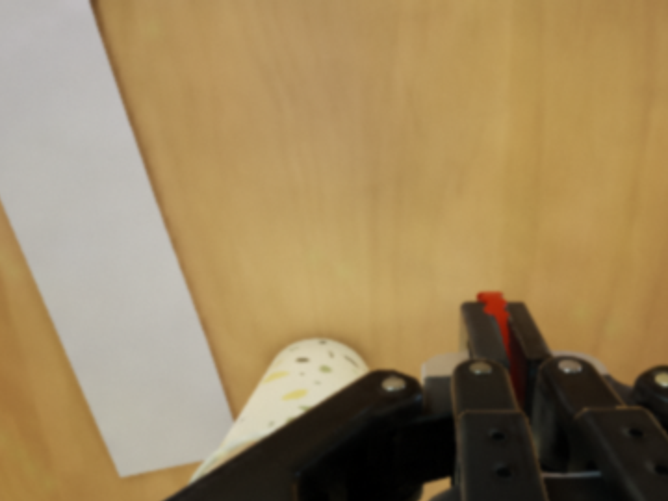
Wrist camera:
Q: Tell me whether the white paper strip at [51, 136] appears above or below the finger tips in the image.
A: Above
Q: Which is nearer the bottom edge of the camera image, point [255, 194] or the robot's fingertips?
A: The robot's fingertips
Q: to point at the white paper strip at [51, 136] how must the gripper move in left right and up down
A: Left: 0.183 meters; up: 0.037 meters
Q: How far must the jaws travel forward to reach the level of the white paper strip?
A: About 0.145 meters
